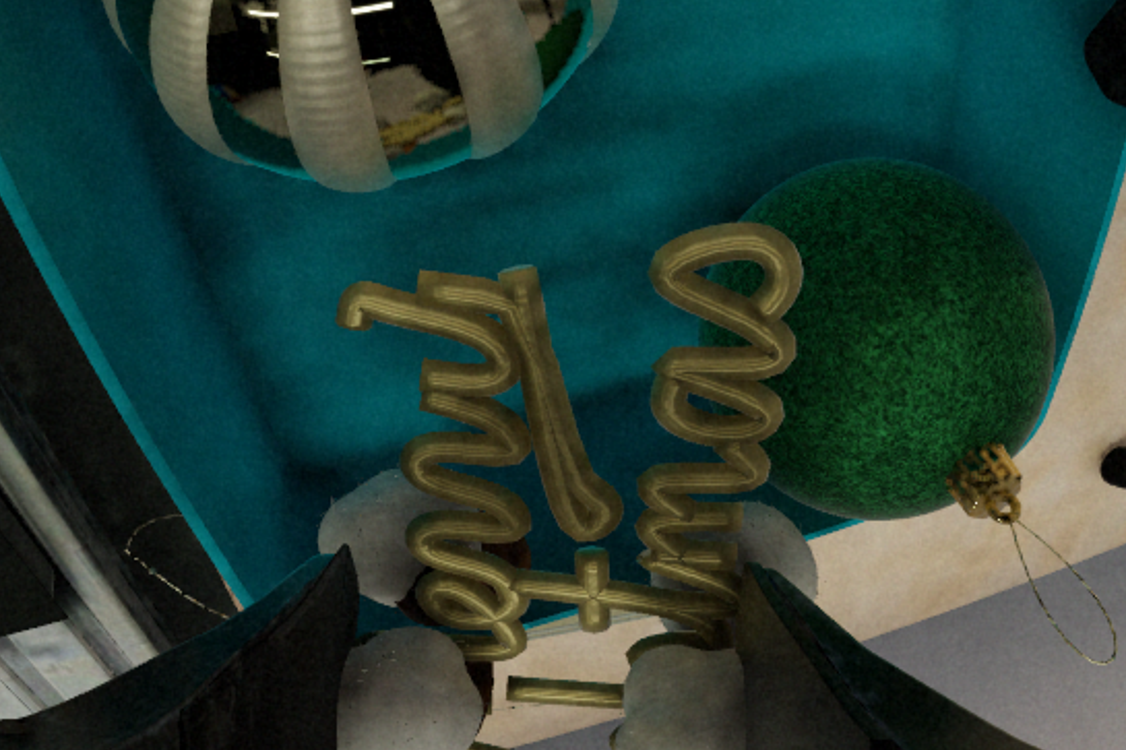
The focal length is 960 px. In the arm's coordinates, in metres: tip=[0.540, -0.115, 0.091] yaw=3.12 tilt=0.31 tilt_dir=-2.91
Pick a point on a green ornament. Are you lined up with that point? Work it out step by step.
Green ornament: at (912, 253)
Going straight down, the gripper lands at: (441, 245)
Offset right in the picture ≈ 0.076 m
Offset up in the picture ≈ 0.022 m
Picture right, in the arm's axes = (cos(yaw), sin(yaw)) = (cos(3.12), sin(3.12)) = (-1.000, 0.022)
Picture up, in the arm's axes = (-sin(yaw), cos(yaw)) = (-0.022, -1.000)
Move = offset right × picture right + offset up × picture up = 0.076 × (-1.000, 0.022) + 0.022 × (-0.022, -1.000) = (-0.076, -0.020) m
New position = tip + move = (0.540, -0.115) + (-0.076, -0.020) = (0.464, -0.135) m
Distance to move = √((-0.076)² + (-0.020)²) = 0.079 m
Lined up (within 0.02 m)? 0.079 ≥ 0.02, so no
